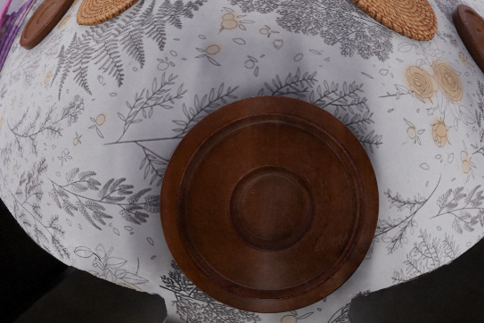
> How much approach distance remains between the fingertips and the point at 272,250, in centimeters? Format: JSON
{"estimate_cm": 1.9}
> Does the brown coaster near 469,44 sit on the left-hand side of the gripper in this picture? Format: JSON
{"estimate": false}
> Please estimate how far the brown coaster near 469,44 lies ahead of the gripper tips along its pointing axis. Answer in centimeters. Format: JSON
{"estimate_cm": 4.3}
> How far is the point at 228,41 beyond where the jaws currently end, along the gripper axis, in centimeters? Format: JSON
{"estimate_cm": 4.9}
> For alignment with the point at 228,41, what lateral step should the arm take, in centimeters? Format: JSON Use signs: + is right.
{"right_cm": -1.8}
